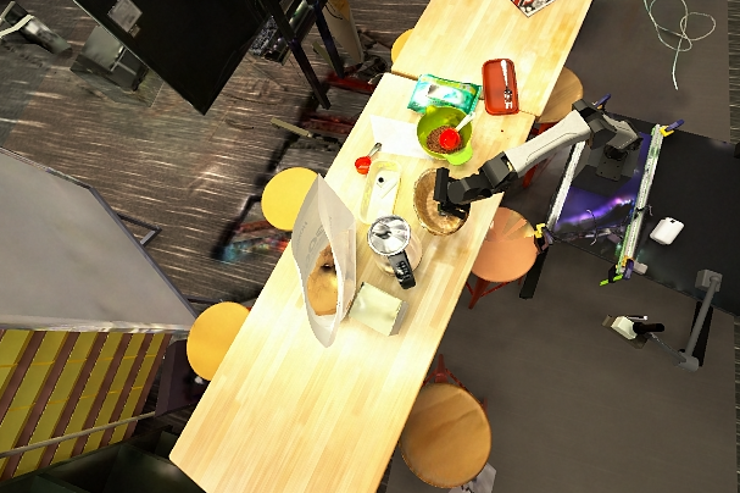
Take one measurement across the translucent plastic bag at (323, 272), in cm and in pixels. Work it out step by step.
Actual size: about 38.6 cm
Edge pixels: (323, 179), (323, 346)
Size in pixels = 346 - 179 = 167 px
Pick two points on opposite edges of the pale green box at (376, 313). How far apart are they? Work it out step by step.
Actual size: about 10.1 cm
Edge pixels: (370, 328), (387, 293)
Size in pixels = sqrt((387 - 370)^2 + (328 - 293)^2) = 39 px
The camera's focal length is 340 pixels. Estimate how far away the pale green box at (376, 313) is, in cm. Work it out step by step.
Depth = focal length * actual size / size in pixels = 340 * 10.1 / 39 = 88.1 cm
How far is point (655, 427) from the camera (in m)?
1.671
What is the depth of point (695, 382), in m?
1.704
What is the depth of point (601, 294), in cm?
188.0
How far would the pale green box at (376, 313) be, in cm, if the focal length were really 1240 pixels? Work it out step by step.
Depth = focal length * actual size / size in pixels = 1240 * 10.1 / 39 = 321.1 cm
